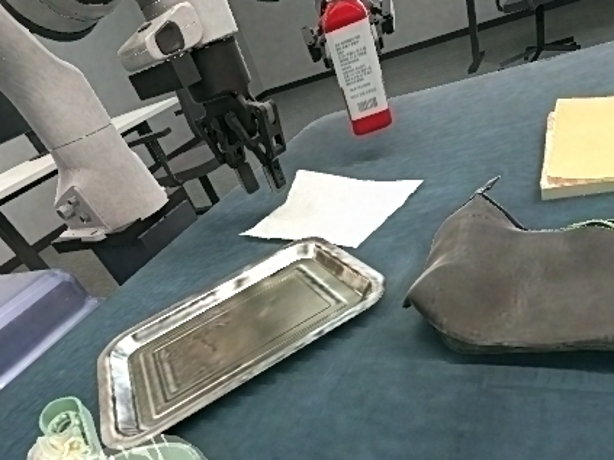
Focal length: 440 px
Report the depth value at the red bottle at (372, 106). Use a full sentence.

The scene depth at the red bottle at (372, 106) is 686 mm.

From the viewpoint of this shot, is the point at (552, 446) under 410 mm away? Write 1 for yes and 0 for no.

1

Figure out whether the steel tray at (282, 308) or the gray cloth pouch at (542, 295) is nearer the camera. Use a full sentence.

Comparing the gray cloth pouch at (542, 295) and the steel tray at (282, 308), the smaller distance from the camera belongs to the gray cloth pouch.

Is the point at (349, 382) further away from the camera than the white paper sheet at (344, 199)? Write 1 for yes and 0 for no.

0

From this vantage point, how far off is the point at (356, 357)? Use a full sentence.

From where the picture was taken, the point at (356, 357) is about 319 mm away.

I'd like to know the distance between the point at (349, 382) and the red bottle at (372, 106). Use a full sentence.

The estimated distance from the red bottle at (372, 106) to the point at (349, 382) is 476 mm.

Between the point at (135, 414) and the steel tray at (282, 308), what's the distance? Use a full sentence.

The segment joining the point at (135, 414) and the steel tray at (282, 308) has a length of 156 mm.

